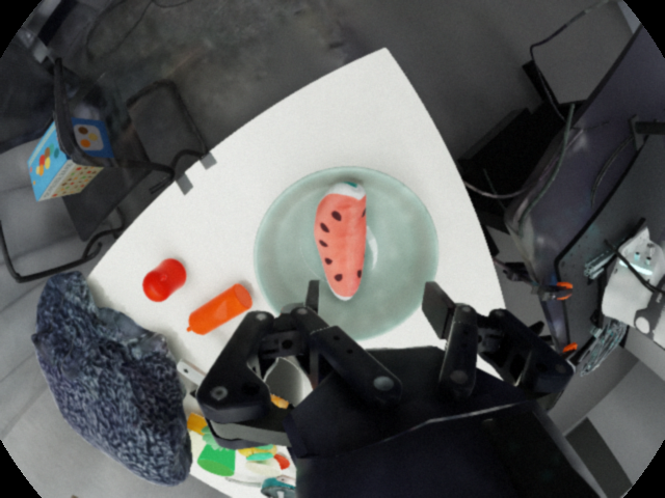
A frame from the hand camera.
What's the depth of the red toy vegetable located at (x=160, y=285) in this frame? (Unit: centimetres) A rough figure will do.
26 centimetres

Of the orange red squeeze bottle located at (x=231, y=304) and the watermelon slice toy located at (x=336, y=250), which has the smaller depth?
the watermelon slice toy

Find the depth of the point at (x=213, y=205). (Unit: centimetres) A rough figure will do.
29 centimetres

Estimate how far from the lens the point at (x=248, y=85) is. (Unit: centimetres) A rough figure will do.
90 centimetres

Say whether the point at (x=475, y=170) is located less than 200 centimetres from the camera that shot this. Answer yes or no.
yes

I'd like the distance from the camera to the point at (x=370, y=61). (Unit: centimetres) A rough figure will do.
25 centimetres

